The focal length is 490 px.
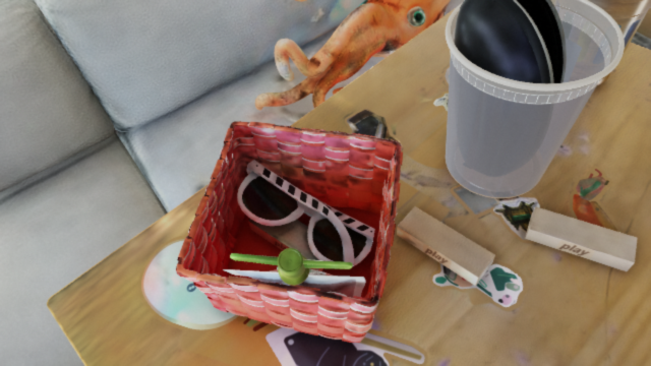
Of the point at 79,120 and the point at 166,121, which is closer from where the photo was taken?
the point at 79,120

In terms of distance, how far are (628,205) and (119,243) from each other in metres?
0.997

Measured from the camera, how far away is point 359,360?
1.130ft

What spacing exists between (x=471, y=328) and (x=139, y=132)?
3.722 feet

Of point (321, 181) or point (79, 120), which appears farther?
point (79, 120)

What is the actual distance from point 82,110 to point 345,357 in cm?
106.9

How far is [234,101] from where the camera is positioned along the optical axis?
4.367ft

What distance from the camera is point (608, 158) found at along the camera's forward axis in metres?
0.441

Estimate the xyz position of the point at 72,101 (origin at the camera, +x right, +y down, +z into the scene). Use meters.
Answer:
(-0.597, -0.193, 1.152)

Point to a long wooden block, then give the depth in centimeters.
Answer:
(560,230), 38.2 centimeters

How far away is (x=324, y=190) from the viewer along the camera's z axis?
1.367 ft

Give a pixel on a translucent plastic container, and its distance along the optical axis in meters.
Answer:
(502, 135), 0.354 meters

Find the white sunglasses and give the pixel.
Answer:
(279, 207)

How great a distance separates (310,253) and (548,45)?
0.814ft

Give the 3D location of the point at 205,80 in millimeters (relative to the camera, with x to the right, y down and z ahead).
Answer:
(-321, -275, 1313)

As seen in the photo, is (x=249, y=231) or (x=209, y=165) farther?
(x=209, y=165)

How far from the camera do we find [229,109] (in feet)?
4.319

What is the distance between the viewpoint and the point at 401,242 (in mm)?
402

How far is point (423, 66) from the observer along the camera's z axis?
53.8 centimetres

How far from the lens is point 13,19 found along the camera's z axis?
3.323 feet
